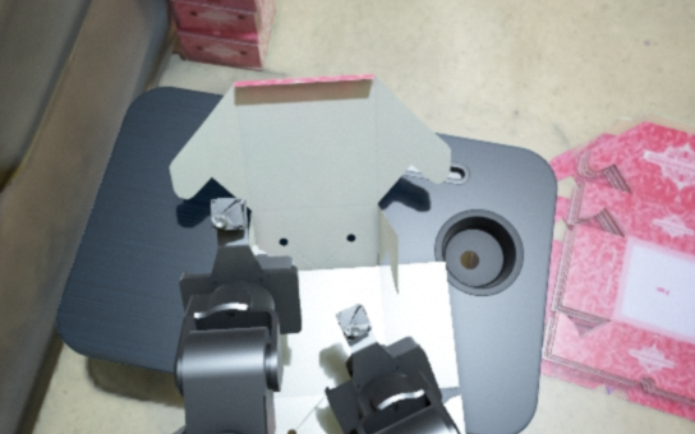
What's the z-distance of the pink box blank at 671,195 from the camera, in inches? A rough figure will do.
37
Which is closer to where the photo was taken from, the point at 155,351 or the red box at 239,31?
point at 155,351
The point at 63,13 vs the point at 648,322, which is nearer the lens?
point at 63,13
Guess how far the point at 242,157 is from the lens. [inches] A rough figure will do.
23
Okay, how far behind the point at 258,277 does the point at 303,171 sit, in inches? A rough figure will do.
5
What distance is the point at 311,112 from the camera at, in inches? A rough figure will do.
23
The red box at 239,31 to the pink box blank at 671,195, how far, in inches? A rough figure will do.
30
